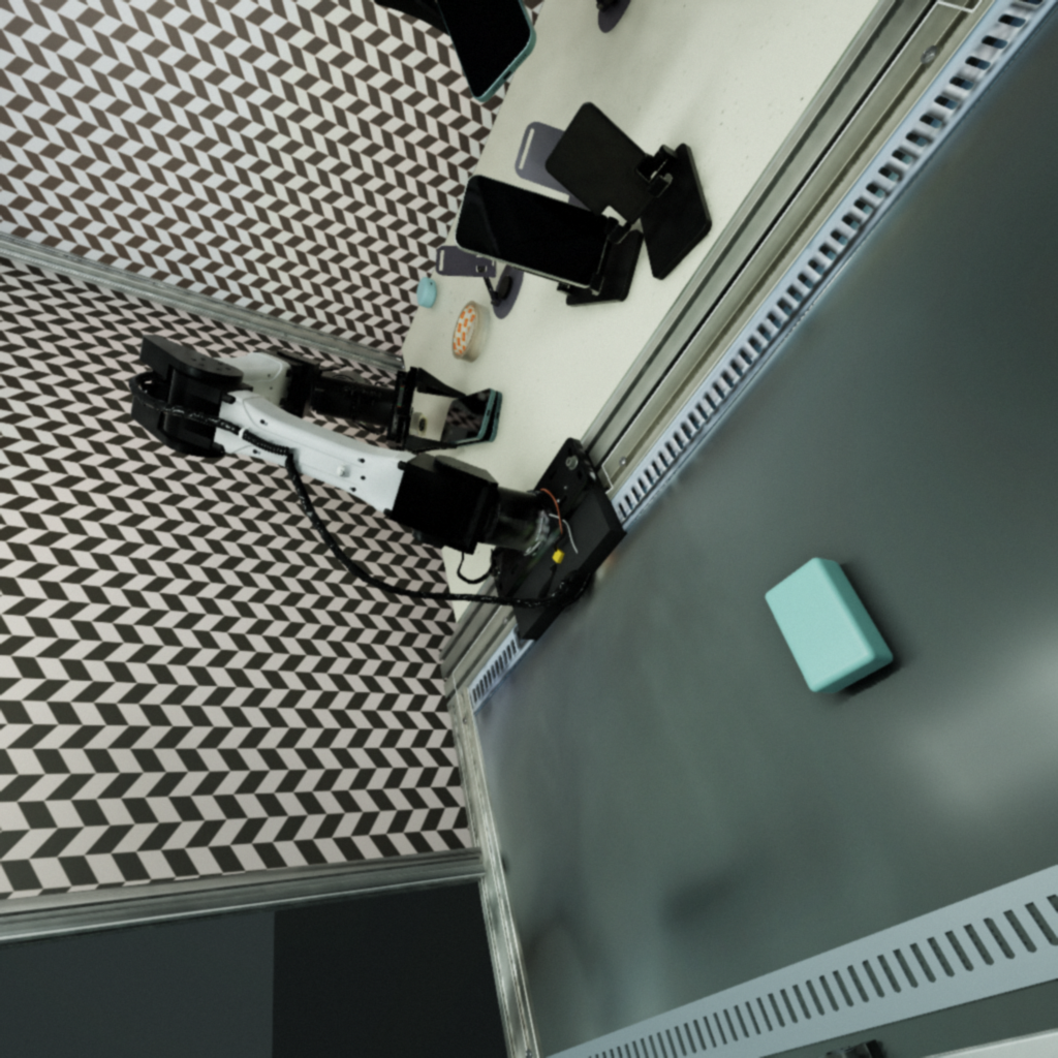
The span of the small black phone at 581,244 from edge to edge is 7.2cm.
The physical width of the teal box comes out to 4.9cm.
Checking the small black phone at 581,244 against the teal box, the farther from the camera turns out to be the small black phone.
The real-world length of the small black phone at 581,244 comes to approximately 14.6cm.
